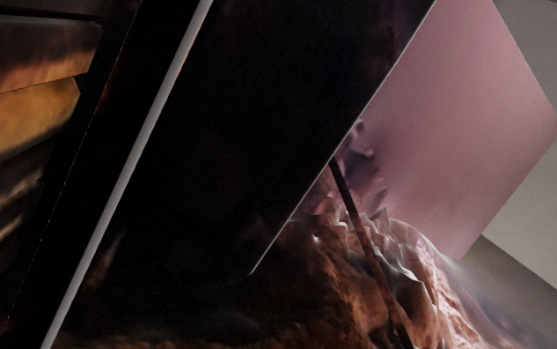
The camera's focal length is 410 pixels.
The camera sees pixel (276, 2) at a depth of 82.2cm.
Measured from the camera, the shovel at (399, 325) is 120.6cm away.
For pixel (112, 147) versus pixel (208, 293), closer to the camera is pixel (112, 147).
